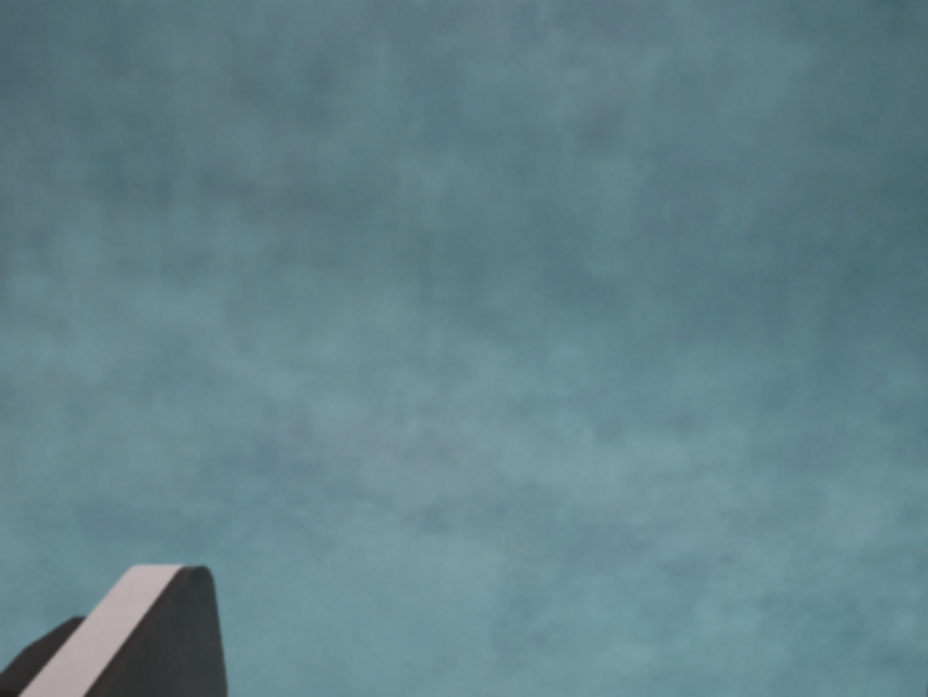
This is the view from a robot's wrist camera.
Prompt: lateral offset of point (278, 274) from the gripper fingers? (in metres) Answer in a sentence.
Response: Taken left-right from the claw, point (278, 274) is located 0.053 metres to the left.

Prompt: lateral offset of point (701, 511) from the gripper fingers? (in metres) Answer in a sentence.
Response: Taken left-right from the claw, point (701, 511) is located 0.034 metres to the right.

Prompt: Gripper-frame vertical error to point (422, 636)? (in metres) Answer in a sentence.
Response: The up/down offset of point (422, 636) from the tool axis, in gripper coordinates, is 0.059 metres down.

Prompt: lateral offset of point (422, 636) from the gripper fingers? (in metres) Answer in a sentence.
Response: Taken left-right from the claw, point (422, 636) is located 0.027 metres to the left.

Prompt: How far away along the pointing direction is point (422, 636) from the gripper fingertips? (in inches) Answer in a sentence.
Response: Counting only the direction the gripper points, point (422, 636) is ahead of the jaw tips by 3.0 inches.

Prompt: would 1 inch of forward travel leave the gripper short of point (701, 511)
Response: yes

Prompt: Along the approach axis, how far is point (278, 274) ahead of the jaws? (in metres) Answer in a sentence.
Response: Looking down the gripper's axis, the fingertips are behind point (278, 274) by 0.076 metres.

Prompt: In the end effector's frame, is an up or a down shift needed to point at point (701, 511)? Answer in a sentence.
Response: To aim directly at point (701, 511), the end effector must shift, in its own frame, down.

